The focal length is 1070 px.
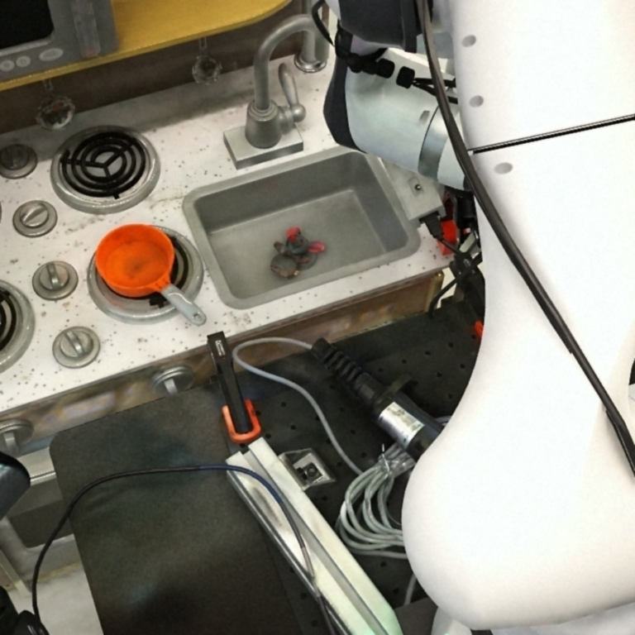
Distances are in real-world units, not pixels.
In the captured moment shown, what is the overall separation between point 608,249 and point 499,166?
66 mm

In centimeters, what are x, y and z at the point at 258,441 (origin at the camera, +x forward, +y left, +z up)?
(94.8, 5.2, -11.0)

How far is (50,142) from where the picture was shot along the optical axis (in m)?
1.359

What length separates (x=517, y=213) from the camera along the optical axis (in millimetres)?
519

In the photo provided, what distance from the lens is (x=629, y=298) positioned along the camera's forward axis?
0.505 m

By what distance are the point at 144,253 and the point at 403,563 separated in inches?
20.07

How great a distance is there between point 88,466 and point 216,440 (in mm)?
119

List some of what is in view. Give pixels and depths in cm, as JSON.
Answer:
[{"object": "tap lever", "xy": [288, 88], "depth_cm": 132.9}, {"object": "grey mouse toy", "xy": [294, 250], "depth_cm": 134.8}, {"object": "tap spout", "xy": [268, 47], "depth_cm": 121.8}, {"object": "orange pot", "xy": [134, 269], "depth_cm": 123.9}, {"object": "black cylindrical handle", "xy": [397, 406], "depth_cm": 97.8}, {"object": "grey cable", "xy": [392, 457], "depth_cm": 97.5}]

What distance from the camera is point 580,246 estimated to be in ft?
1.658

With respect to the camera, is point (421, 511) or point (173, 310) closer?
point (421, 511)

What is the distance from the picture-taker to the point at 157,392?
1.245 metres

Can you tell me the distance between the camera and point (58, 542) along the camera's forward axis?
1.544m

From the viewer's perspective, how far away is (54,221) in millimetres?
1291

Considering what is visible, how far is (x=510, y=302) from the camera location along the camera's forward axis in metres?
0.533

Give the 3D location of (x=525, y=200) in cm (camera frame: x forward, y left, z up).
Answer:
(51.4, -10.0, 5.6)

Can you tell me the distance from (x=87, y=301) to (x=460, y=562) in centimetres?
81.0

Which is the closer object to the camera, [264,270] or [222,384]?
[222,384]

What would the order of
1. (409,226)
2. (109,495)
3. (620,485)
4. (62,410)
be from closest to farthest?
1. (620,485)
2. (109,495)
3. (62,410)
4. (409,226)
